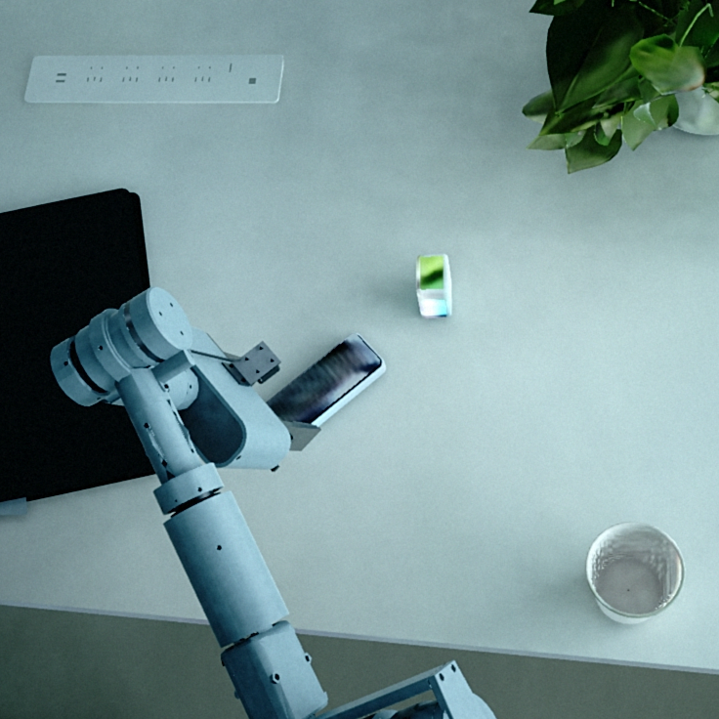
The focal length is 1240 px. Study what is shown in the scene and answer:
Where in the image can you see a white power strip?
(47, 87)

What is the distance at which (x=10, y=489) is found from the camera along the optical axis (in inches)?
48.00

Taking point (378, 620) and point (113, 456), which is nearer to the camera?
point (378, 620)

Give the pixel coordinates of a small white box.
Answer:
(427, 282)

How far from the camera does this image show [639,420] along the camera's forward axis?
1.180 m

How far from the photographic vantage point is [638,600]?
1.110 metres

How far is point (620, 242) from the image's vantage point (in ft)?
4.115

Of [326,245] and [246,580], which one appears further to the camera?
[326,245]

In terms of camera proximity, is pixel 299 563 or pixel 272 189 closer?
pixel 299 563

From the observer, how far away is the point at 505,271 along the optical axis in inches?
49.56

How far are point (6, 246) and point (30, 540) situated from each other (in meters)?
0.324

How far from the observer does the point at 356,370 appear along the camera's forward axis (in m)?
1.217

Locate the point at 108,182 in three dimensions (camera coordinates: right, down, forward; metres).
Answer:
(-0.275, -0.194, 1.363)

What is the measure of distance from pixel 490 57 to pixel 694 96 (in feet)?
0.793

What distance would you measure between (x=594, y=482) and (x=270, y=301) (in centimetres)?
37.6

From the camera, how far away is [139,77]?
1.410 meters

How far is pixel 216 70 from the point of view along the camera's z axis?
1399 millimetres

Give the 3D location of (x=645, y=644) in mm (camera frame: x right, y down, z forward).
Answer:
(253, 252, 1099)

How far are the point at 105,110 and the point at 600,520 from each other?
711 mm
